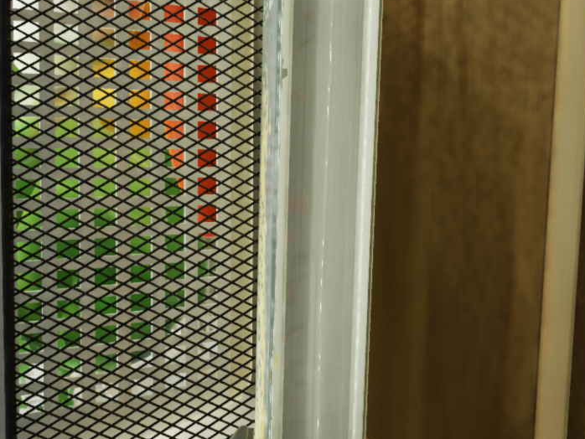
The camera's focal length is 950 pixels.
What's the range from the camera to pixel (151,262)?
approximately 34.8 cm

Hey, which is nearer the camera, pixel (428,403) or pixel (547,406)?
pixel (547,406)

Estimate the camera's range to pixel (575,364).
approximately 18.9 cm

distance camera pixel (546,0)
approximately 16.9 cm

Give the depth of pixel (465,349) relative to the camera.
approximately 19.7 cm

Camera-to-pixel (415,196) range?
approximately 21.6 cm

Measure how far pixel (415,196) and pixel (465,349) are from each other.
approximately 3.8 cm

